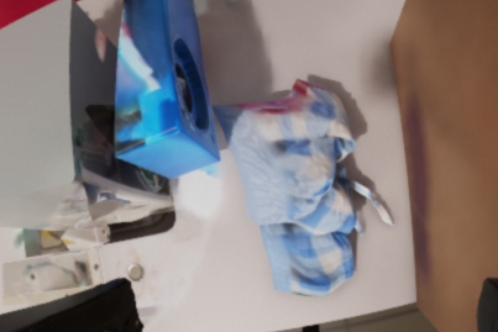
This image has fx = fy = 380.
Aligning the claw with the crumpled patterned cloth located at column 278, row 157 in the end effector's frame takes 3 centimeters left and 4 centimeters down.
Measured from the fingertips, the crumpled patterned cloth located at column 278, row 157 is 28 centimeters away.
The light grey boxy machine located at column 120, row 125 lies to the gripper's left.
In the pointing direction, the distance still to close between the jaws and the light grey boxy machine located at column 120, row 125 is 20 centimeters.
